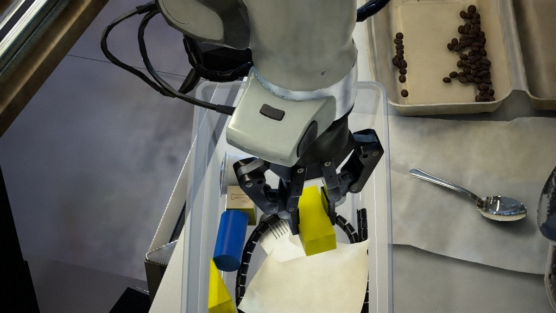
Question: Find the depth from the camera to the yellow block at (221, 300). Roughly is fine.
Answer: 5 feet

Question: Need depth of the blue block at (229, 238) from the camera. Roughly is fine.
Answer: 5 feet

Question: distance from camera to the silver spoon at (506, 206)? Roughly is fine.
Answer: 5 feet

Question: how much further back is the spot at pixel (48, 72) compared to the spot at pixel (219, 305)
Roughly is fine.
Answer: 1 foot

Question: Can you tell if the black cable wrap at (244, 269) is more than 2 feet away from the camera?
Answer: Yes

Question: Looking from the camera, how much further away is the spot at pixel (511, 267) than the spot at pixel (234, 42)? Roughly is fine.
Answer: 1 foot

